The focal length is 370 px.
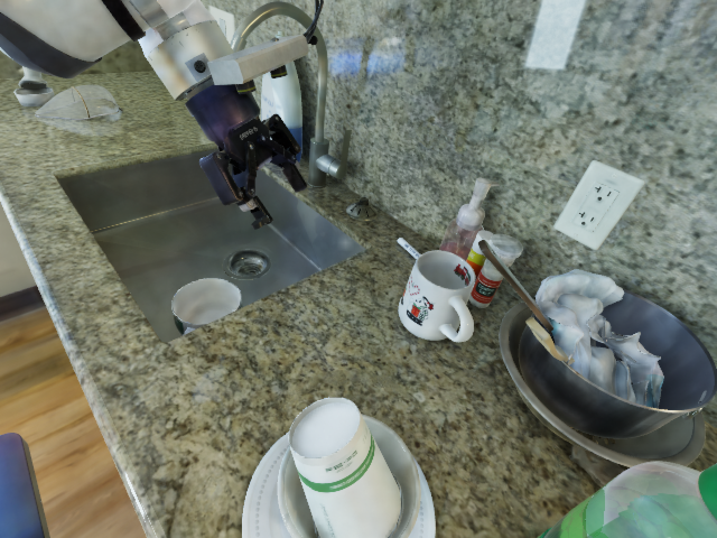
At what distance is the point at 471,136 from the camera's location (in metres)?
0.62

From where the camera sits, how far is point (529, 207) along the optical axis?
1.945 feet

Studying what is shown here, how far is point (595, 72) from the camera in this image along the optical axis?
467 mm

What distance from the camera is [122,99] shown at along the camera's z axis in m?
1.13

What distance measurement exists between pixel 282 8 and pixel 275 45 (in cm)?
30.2

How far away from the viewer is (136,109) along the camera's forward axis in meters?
1.09

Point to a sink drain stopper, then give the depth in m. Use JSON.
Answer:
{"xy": [356, 212], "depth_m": 0.799}

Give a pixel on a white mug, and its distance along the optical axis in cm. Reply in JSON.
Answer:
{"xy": [424, 299], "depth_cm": 52.4}

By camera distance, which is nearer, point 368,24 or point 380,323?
point 380,323

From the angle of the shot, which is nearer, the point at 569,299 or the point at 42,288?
the point at 569,299

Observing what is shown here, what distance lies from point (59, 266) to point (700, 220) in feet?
2.91

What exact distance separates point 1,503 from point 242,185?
41.6 centimetres

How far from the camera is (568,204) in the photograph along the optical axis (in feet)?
1.79

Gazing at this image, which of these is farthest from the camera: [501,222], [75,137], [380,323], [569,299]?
[75,137]

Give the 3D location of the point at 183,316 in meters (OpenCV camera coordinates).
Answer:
(-0.335, 0.091, 0.714)

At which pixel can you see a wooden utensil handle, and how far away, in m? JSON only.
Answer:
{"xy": [532, 322], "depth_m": 0.340}

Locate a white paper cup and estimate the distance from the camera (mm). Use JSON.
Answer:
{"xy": [346, 473], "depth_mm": 287}

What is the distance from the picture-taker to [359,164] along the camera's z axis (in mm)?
839

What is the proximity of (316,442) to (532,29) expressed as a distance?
0.57 m

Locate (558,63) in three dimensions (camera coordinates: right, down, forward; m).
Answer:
(0.264, -0.271, 0.492)

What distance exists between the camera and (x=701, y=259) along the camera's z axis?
1.506 ft

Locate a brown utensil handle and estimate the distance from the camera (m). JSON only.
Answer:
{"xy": [525, 298], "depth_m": 0.425}
